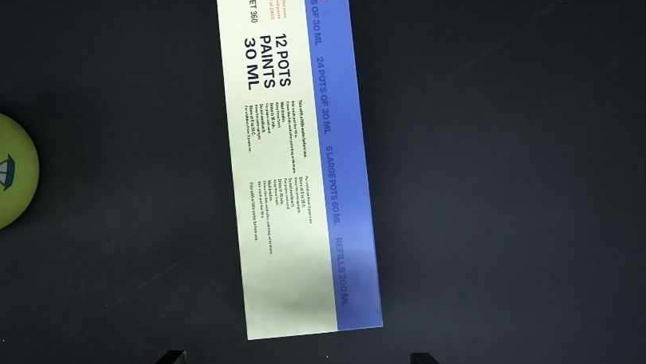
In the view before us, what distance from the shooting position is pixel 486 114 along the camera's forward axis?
0.23 metres

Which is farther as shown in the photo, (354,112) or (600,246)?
(600,246)

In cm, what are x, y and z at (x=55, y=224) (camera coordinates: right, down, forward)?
(-18.0, 2.8, 20.6)

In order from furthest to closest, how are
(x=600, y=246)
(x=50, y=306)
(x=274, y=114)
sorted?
(x=600, y=246) → (x=50, y=306) → (x=274, y=114)

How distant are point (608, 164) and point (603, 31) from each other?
0.09 metres

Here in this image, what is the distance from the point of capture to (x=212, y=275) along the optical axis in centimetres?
21.1

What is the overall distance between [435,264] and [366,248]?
0.07 metres

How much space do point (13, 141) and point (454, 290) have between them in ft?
0.96

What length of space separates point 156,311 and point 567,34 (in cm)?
32.8

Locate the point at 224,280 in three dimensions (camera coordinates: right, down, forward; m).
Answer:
(-0.066, 0.065, 0.211)

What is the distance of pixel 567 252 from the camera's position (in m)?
0.23

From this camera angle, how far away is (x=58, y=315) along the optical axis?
0.20 m

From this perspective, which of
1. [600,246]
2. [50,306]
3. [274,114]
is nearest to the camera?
[274,114]

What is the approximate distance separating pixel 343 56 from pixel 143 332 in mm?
211

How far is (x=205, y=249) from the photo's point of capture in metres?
0.21

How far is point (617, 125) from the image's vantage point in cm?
23.8

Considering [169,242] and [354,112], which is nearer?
[354,112]

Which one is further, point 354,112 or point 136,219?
point 136,219

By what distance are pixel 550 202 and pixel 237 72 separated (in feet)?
0.70

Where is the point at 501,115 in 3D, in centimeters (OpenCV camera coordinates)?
(11.6, -4.3, 23.4)

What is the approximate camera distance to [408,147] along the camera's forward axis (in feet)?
0.75

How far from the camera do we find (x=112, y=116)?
215 mm

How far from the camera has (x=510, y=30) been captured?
0.785 feet
